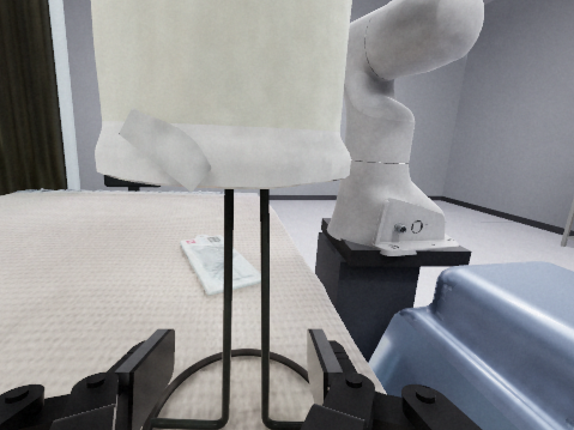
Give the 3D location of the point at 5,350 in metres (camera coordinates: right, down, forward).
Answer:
(-0.244, 0.115, 0.224)

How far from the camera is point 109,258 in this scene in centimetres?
39.4

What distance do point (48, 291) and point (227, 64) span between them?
37.2 cm

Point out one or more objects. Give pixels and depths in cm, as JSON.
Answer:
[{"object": "black toilet paper stand", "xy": [265, 389], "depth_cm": 17.8}]

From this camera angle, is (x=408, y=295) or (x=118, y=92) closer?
(x=118, y=92)

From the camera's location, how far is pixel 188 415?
19.3cm

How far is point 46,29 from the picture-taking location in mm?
826

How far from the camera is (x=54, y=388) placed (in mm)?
199

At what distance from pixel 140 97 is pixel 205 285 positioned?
0.283m

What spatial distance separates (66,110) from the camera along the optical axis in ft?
3.017

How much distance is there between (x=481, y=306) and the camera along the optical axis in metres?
0.339

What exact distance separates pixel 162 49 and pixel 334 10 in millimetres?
64

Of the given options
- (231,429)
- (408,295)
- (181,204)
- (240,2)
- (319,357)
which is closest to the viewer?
(240,2)

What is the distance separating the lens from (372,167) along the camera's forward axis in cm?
43.6

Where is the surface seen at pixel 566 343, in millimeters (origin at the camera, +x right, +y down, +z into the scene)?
(250, 113, 271)

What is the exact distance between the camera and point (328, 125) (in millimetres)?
110

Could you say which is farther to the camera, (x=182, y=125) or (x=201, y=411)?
(x=201, y=411)

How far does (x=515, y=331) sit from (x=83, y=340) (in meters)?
0.426
